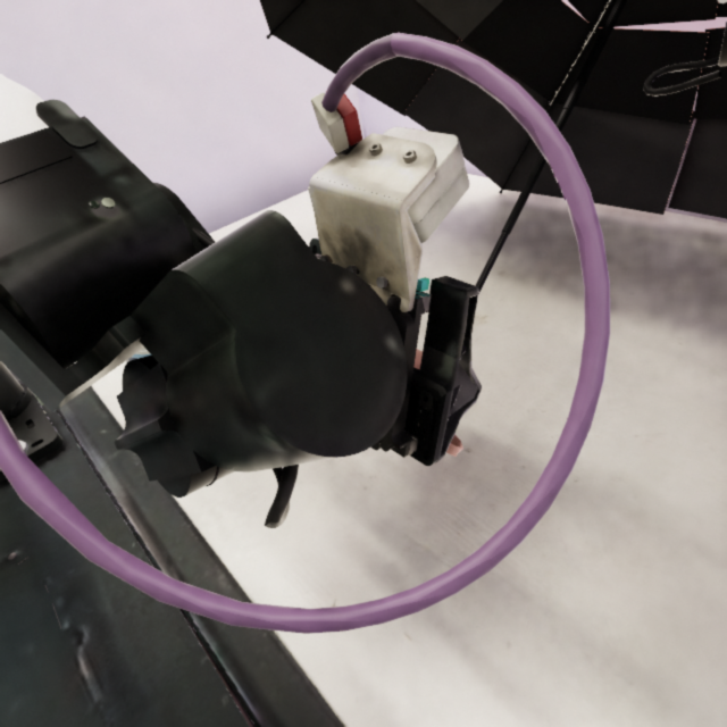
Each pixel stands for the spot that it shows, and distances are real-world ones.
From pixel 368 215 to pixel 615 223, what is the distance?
1.908ft

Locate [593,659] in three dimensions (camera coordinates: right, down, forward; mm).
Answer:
(128, 165, 270)

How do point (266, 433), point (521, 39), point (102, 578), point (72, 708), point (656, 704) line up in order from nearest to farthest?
1. point (266, 433)
2. point (656, 704)
3. point (72, 708)
4. point (102, 578)
5. point (521, 39)

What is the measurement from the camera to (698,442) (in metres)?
0.37

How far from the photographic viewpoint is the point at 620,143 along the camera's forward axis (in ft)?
2.13

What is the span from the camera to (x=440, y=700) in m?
0.27

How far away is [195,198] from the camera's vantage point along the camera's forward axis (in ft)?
2.79

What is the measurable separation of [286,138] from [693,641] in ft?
3.06

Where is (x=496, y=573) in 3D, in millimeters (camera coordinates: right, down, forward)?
(87, 136, 315)

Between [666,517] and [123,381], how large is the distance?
1.127 feet

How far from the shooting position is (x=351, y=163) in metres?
0.21

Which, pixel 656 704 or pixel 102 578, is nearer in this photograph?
pixel 656 704

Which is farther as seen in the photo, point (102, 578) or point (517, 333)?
point (517, 333)

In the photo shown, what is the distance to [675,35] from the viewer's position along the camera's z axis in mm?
518

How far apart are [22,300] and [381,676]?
26.4 centimetres

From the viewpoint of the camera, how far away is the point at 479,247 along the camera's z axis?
659 mm

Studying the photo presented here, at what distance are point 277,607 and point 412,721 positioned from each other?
0.611 ft

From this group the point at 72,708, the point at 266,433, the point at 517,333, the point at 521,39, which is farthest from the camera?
the point at 521,39

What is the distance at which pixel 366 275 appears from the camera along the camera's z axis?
0.756 ft

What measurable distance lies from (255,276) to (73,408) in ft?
1.65

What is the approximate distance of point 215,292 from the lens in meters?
0.12

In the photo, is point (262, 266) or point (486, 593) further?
point (486, 593)

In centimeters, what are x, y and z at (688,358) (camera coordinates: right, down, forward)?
(29.6, -0.5, 44.1)
